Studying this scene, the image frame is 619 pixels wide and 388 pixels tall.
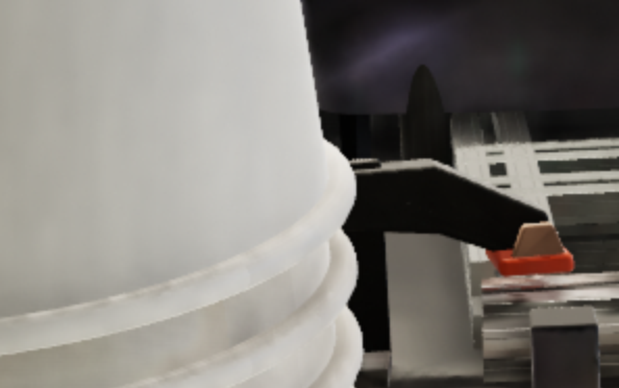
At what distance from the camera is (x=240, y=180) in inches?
9.52

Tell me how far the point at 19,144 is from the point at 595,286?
0.752m

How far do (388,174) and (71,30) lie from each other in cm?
72.7

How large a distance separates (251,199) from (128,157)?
0.67 inches

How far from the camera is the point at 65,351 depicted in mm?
232

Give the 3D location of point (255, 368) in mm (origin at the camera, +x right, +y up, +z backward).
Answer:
(-5, -17, -242)

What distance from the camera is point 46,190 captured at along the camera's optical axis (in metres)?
0.228

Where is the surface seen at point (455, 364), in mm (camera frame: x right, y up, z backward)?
(59, -69, -978)

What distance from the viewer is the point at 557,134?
1353 millimetres

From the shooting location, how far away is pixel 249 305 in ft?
0.805

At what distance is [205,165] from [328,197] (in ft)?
0.077

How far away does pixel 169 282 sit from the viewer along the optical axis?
0.234 m

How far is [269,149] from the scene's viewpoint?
0.808 ft

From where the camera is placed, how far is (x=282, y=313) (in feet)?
0.822

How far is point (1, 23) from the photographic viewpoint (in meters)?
0.224

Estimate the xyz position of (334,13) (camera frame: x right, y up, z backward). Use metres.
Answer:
(0.013, 0.092, -1.226)

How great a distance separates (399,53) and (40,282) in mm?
1007
